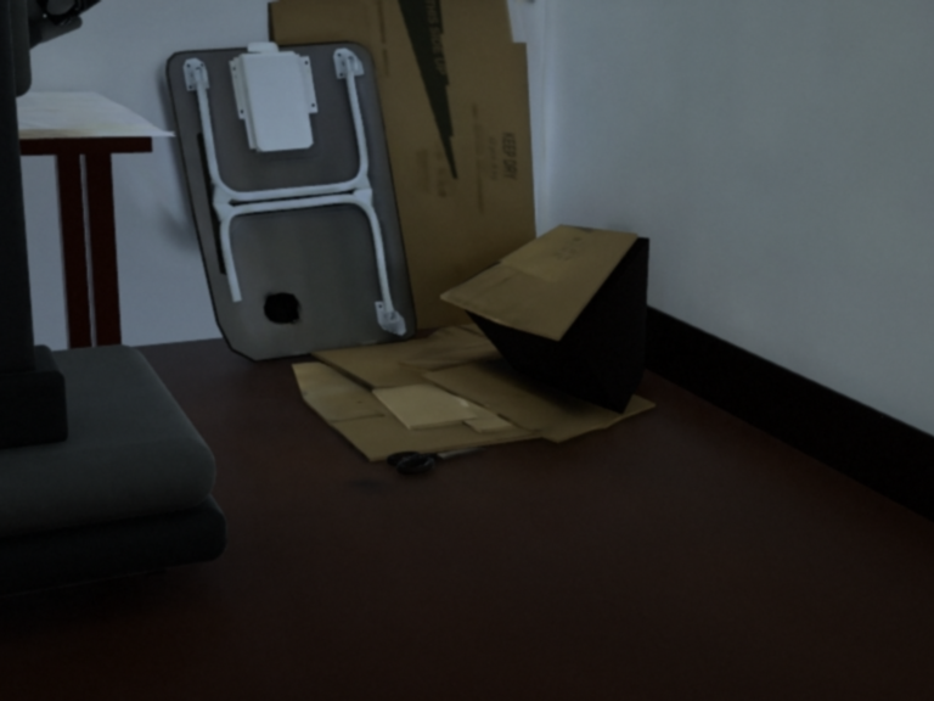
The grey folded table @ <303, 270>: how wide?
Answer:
0.41 m
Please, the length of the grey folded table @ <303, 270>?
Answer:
0.60 m
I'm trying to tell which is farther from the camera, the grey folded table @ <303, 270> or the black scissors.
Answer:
The grey folded table
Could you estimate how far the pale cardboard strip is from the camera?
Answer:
2.28 m
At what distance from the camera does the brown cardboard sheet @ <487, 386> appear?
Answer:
2.36 m
